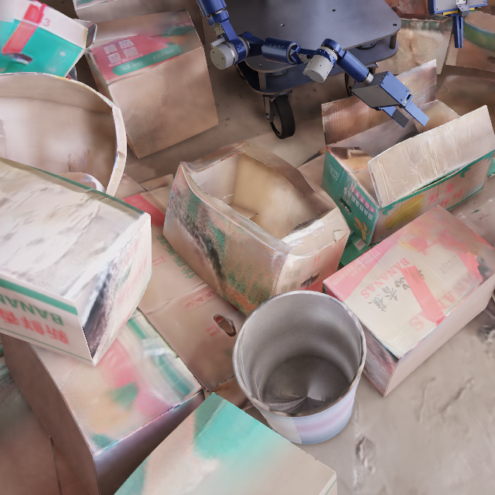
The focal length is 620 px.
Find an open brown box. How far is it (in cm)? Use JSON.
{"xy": [240, 247], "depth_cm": 152.8}
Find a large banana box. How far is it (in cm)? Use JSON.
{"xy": [83, 261], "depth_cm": 114.3}
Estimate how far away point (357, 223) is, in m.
1.81
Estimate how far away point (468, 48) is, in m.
2.21
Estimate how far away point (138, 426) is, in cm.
117.0
